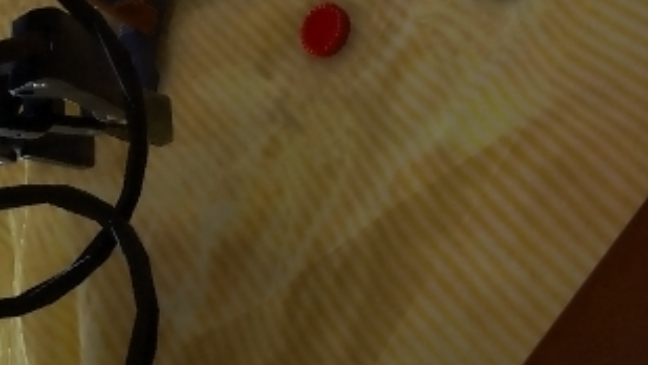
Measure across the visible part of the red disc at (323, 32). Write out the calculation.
True size ≈ 3.2 cm
Edge pixels: (310, 53), (341, 6)
Apparent size = √((341 - 310)² + (53 - 6)²) = 56 px
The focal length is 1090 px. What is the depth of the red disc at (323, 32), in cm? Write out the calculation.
Distance = focal length × true size / apparent size = 1090 × 3.2 / 56 = 62.3 cm
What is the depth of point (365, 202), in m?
0.547
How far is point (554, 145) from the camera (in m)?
0.498
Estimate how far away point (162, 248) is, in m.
0.598
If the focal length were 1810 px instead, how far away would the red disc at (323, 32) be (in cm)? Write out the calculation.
Distance = focal length × true size / apparent size = 1810 × 3.2 / 56 = 103.4 cm
